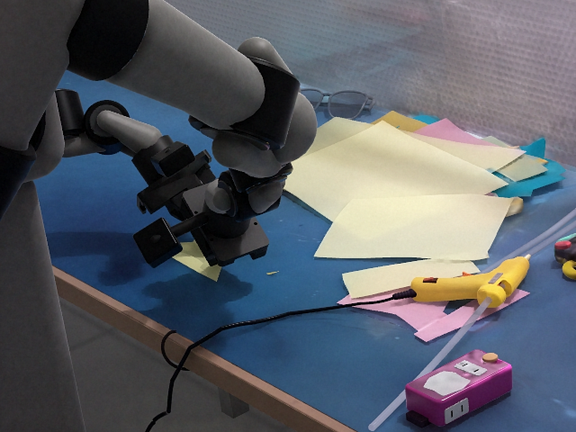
Depth-wise, which is further back, the purple power strip @ (463, 373) or the teal paper sheets @ (534, 181)? Answer in JSON.

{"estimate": "teal paper sheets"}

What's the extra depth of pixel (112, 329) beyond the pale yellow paper sheet @ (401, 274) in metres? Answer in JSON.

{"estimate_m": 1.60}

What distance separates the yellow hot glue gun @ (508, 276) from the camera in metres? Answer in JSON.

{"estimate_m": 1.74}

Which of the two, pixel (98, 424) or pixel (193, 216), is further from the camera? Answer in JSON.

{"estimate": "pixel (98, 424)"}

Would you say pixel (230, 128) lies more than 0.8 m from where the camera is? Answer in JSON.

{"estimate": true}

Distance of pixel (429, 274) from the lens in metres? Answer in JSON.

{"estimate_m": 1.81}

